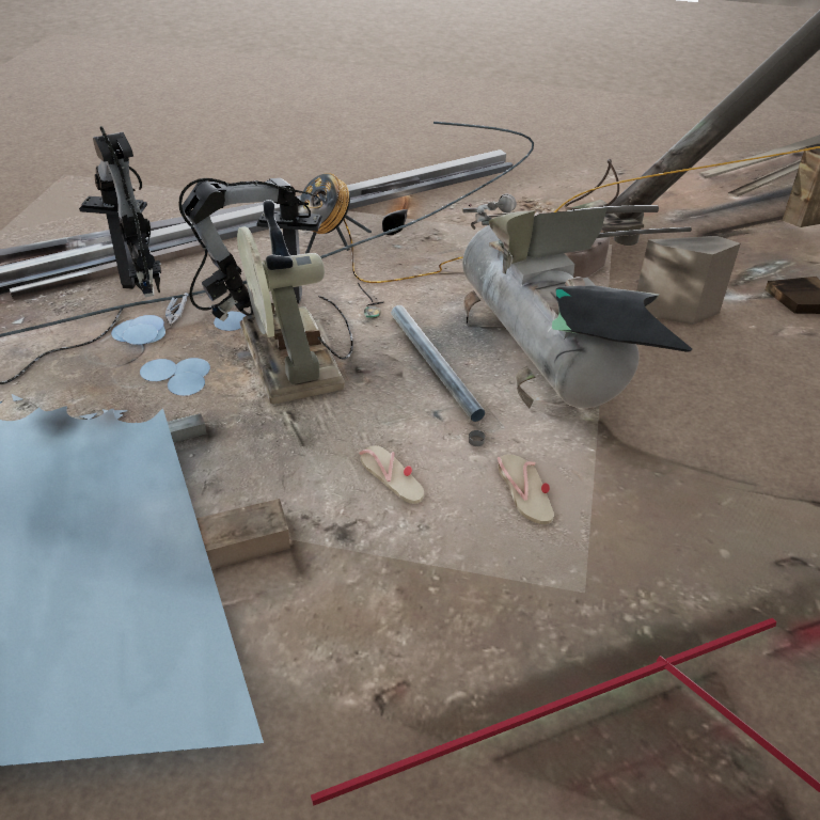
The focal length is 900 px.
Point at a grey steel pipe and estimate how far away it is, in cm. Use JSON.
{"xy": [406, 321], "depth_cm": 312.8}
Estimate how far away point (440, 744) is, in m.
1.991
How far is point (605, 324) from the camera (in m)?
2.592
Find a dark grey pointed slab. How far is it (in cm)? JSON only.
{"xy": [604, 310], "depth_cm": 261.5}
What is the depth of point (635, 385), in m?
2.970
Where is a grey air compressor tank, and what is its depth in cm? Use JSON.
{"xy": [503, 276], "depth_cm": 295.3}
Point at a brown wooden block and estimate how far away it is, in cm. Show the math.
Location: (245, 530)
Edges: (204, 544), (286, 522)
Span in the image = √((286 - 204)² + (544 - 522)²) = 85 px
Physical span ≈ 21.6 cm
Depth = focal length × physical span / span in the image = 900 × 21.6 / 85 = 228.7 cm
